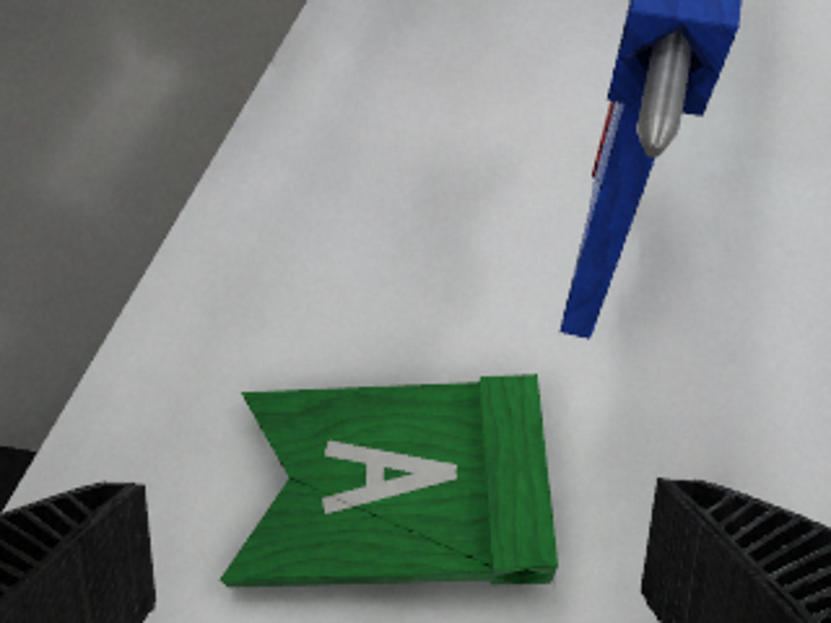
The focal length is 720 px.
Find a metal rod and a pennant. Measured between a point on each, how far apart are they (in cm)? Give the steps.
Metal rod: pixel (671, 71), depth ≈ 10.6 cm
Pennant: pixel (458, 458), depth ≈ 19.0 cm
Difference in the image plane ≈ 6.8 cm
Depth difference = 19.0 − 10.6 = 8.4 cm
Straight-line distance = √(difference in the image plane² + depth difference²) = √(6.8² + 8.4²) = 10.8 cm
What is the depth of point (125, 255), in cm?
118.6
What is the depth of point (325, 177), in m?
0.254
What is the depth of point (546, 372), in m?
0.218
